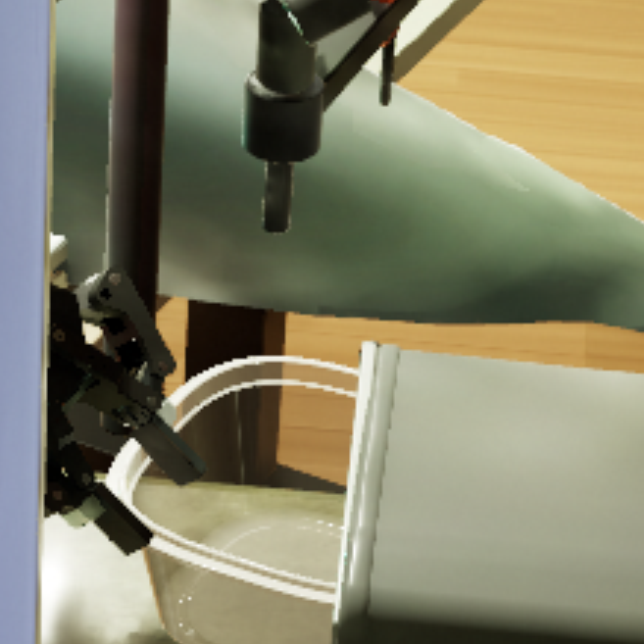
<question>I'd like the distance from the camera to pixel (642, 495).
1) 2.59 meters
2) 1.41 meters</question>
<answer>2</answer>
<question>What's the distance from my viewpoint to pixel (636, 413)?
1) 3.17 meters
2) 1.47 meters</question>
<answer>2</answer>
<question>Between pixel (448, 469) and pixel (636, 413), what's the distance?
1) 0.04 meters
2) 0.06 meters
3) 0.03 meters
4) 0.09 meters</question>
<answer>4</answer>
<question>dist pixel (345, 33) to pixel (169, 636)?
1) 0.64 meters
2) 1.32 meters
3) 0.31 meters</question>
<answer>3</answer>
<question>how far behind pixel (448, 469), depth-wise, is pixel (345, 33)?
1) 0.45 meters
2) 0.83 meters
3) 2.89 meters
4) 1.55 meters</question>
<answer>1</answer>
<question>In terms of depth, which comes first from the camera: pixel (169, 636) or pixel (551, 386)?
1) pixel (551, 386)
2) pixel (169, 636)</question>
<answer>1</answer>
<question>Give an estimate of the distance between pixel (642, 495) and pixel (551, 386).
1) 0.06 meters
2) 0.09 meters
3) 0.20 meters
4) 0.13 meters</question>
<answer>2</answer>
